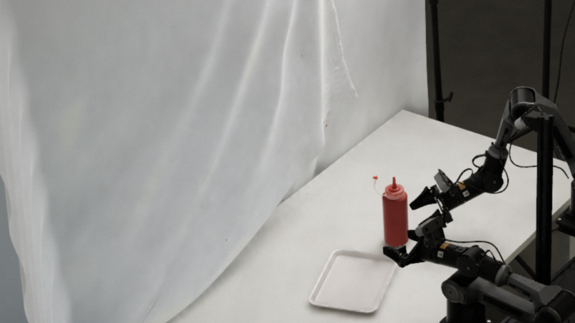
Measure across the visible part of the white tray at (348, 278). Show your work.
Physical span: about 19.3 cm
Edge pixels: (319, 275), (388, 285)
Apparent span = sqrt((388 - 319)^2 + (285 - 275)^2) = 70 px
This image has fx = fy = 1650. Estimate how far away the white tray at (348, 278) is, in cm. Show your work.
Distance from the camera = focal length * physical span / apparent span = 1650 * 19.3 / 70 = 454.9 cm
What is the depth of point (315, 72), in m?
4.566
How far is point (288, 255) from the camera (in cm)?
455.3
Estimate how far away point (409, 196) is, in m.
4.766
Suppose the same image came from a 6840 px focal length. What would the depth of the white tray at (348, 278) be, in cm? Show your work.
Distance from the camera = focal length * physical span / apparent span = 6840 * 19.3 / 70 = 1885.9 cm
